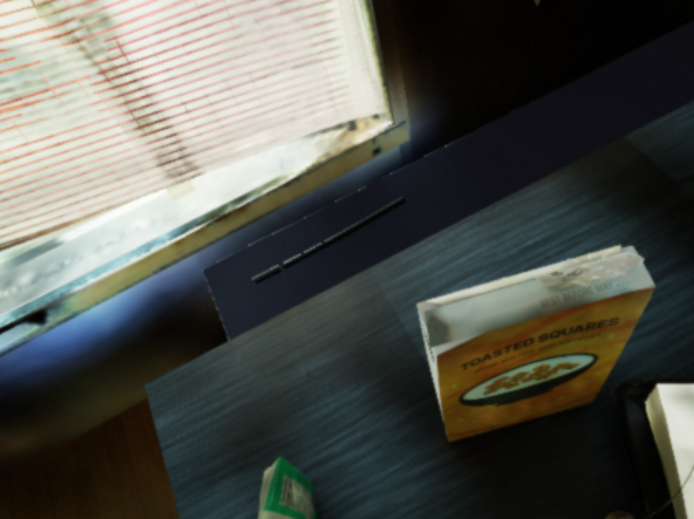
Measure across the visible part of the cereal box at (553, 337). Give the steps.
Real size ~ 19.5 cm
Edges: (431, 372), (641, 313)
Apparent size = sqrt((641 - 431)**2 + (372 - 313)**2) = 218 px
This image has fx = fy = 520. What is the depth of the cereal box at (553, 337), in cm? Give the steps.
Distance = focal length * real size / apparent size = 520 * 19.5 / 218 = 46.5 cm
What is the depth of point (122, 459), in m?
1.596
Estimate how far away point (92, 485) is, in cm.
157.5
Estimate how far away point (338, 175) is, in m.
1.332
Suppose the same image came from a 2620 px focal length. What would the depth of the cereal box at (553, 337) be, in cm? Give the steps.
Distance = focal length * real size / apparent size = 2620 * 19.5 / 218 = 234.4 cm
